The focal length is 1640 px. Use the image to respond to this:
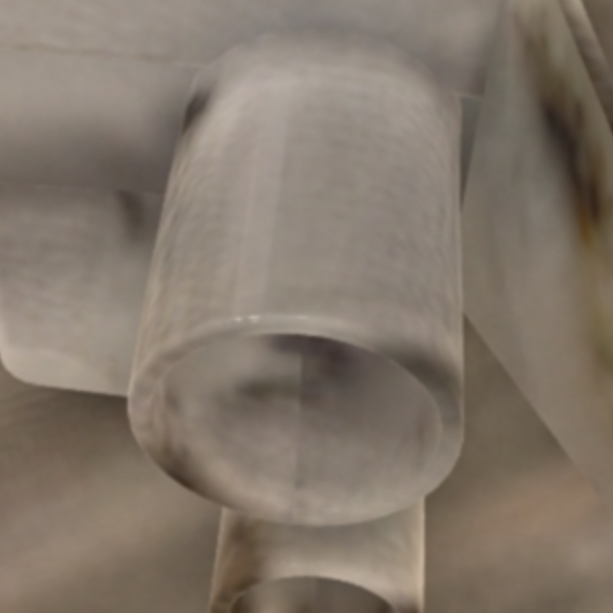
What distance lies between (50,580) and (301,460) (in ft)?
0.231

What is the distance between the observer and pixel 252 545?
0.473 ft

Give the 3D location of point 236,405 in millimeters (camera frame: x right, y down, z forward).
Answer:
(-6, 9, 141)

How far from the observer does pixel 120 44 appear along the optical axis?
146 mm

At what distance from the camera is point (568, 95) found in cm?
12.5

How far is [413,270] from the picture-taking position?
127 millimetres

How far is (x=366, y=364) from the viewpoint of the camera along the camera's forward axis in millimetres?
145

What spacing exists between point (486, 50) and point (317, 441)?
0.120ft

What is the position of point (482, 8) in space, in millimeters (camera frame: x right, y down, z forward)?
(15, -25, 140)

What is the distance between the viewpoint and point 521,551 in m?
0.195

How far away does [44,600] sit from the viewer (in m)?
0.201

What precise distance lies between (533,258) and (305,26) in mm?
28

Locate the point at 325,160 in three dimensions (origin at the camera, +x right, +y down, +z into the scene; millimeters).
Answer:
(1, -11, 131)

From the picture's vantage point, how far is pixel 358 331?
0.119 m

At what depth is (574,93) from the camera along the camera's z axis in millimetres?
124
